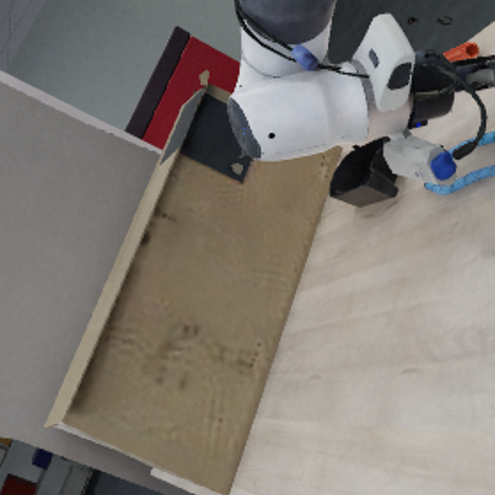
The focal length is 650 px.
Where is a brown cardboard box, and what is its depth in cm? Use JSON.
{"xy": [187, 270], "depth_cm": 123.7}
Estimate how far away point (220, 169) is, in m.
1.315
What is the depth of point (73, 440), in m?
1.646
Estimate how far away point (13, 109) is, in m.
1.795
